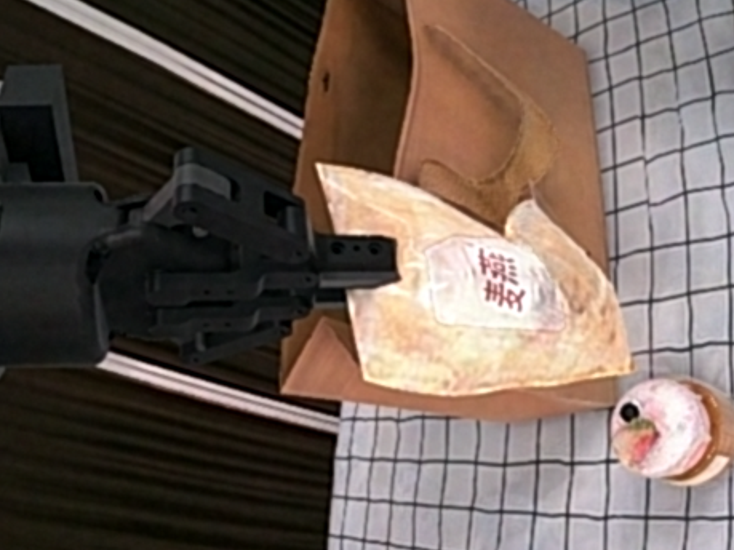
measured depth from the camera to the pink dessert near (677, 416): 16.8 inches.
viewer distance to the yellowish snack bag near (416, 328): 11.1 inches.
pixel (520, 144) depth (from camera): 21.4 inches.
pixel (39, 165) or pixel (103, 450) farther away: Pixel (103, 450).
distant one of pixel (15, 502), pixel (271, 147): Pixel (271, 147).
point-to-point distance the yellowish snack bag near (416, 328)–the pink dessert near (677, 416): 9.7 inches.
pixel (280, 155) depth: 47.2 inches.
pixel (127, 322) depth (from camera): 11.4 inches.
